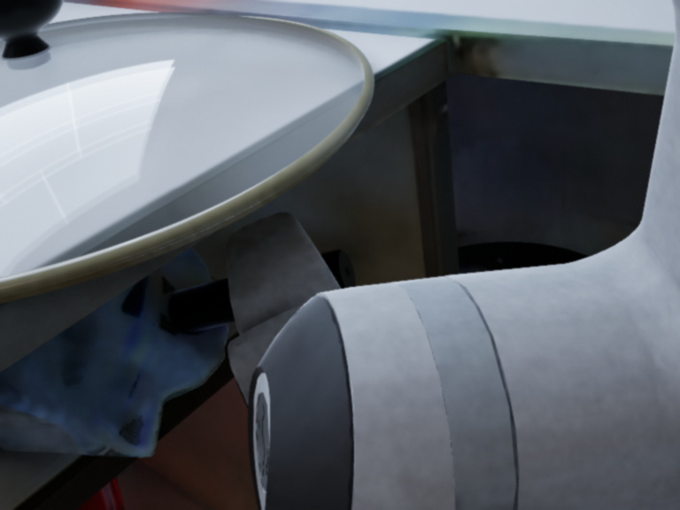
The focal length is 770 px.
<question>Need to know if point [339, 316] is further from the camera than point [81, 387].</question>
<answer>no</answer>
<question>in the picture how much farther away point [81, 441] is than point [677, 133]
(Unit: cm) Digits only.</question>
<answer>26.4</answer>
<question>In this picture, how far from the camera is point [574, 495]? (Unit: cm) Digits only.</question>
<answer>22.6</answer>
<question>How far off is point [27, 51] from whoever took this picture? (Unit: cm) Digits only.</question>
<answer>35.1</answer>
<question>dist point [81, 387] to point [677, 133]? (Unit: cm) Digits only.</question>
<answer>41.5</answer>
